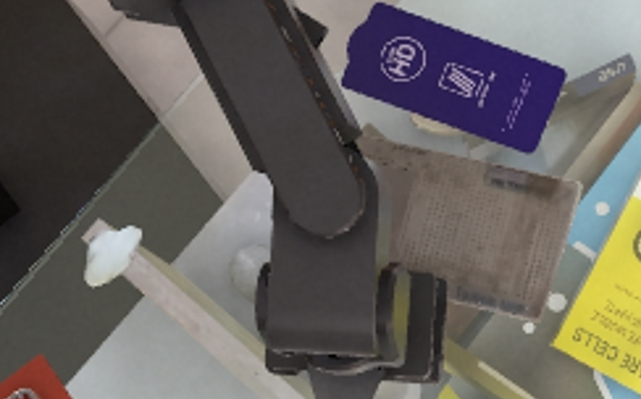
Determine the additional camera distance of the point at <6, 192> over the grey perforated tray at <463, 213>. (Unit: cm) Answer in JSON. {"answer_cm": 90.9}
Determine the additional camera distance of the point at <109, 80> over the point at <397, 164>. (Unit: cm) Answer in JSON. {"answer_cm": 91.7}
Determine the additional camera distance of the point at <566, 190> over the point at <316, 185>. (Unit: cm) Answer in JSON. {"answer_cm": 24.2}
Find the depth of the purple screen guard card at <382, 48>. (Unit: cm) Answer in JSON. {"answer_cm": 95.9}
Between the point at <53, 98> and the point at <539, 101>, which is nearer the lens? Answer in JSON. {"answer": "point at <539, 101>"}
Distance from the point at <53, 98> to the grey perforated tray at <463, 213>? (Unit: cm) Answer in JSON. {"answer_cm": 107.0}
